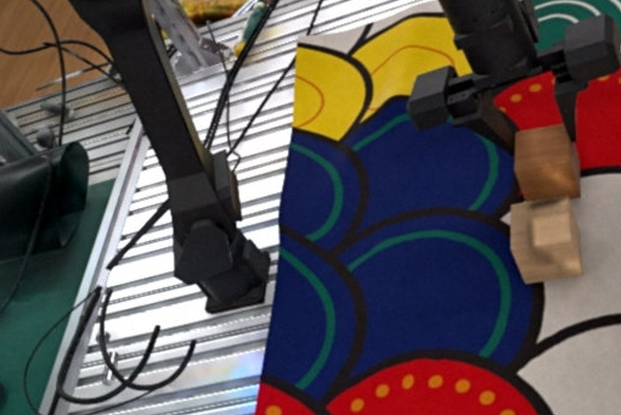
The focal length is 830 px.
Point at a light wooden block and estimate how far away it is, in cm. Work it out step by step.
Location: (534, 241)
Edges: (540, 199), (550, 279)
Span in the image = sqrt((550 - 540)^2 + (279 - 199)^2) = 81 px
Real span: about 6.9 cm
Distance from the camera = focal length * real span / span in the image = 830 * 6.9 / 81 = 70.7 cm
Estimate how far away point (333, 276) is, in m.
0.812
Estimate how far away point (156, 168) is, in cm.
106.3
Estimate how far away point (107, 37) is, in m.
0.626
